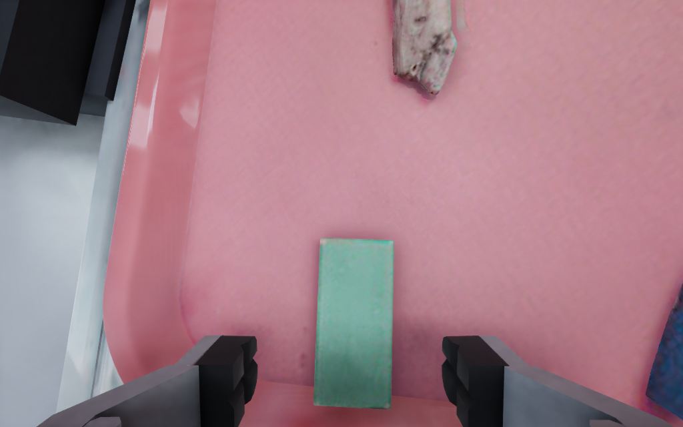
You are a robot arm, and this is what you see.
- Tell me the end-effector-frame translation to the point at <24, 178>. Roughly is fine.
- Left by 18 cm, up by 6 cm, forward by 7 cm.
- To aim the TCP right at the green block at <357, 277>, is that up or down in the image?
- Up.
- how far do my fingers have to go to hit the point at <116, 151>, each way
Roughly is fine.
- Left by 11 cm, up by 7 cm, forward by 4 cm.
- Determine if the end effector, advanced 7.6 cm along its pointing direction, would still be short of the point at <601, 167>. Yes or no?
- No.
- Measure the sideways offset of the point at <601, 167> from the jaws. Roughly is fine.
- Right by 11 cm.
